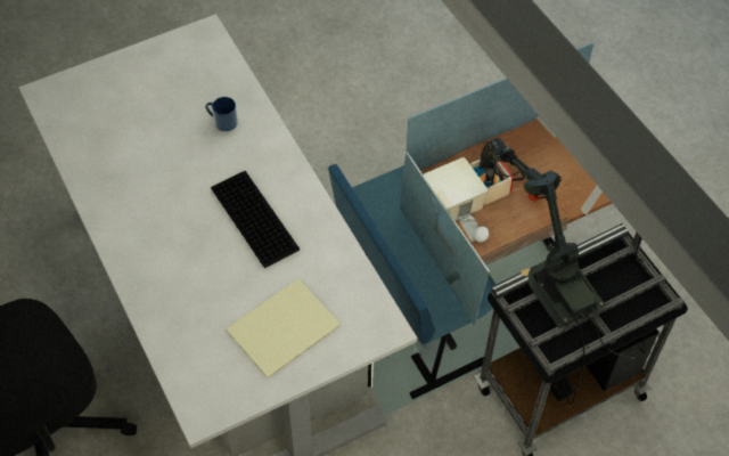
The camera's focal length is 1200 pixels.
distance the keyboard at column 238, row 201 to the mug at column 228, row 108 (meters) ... 0.37
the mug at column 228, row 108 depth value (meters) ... 4.06
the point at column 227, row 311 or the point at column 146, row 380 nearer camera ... point at column 227, row 311
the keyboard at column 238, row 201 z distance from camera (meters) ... 3.88
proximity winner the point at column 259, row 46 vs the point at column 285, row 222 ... point at column 285, row 222
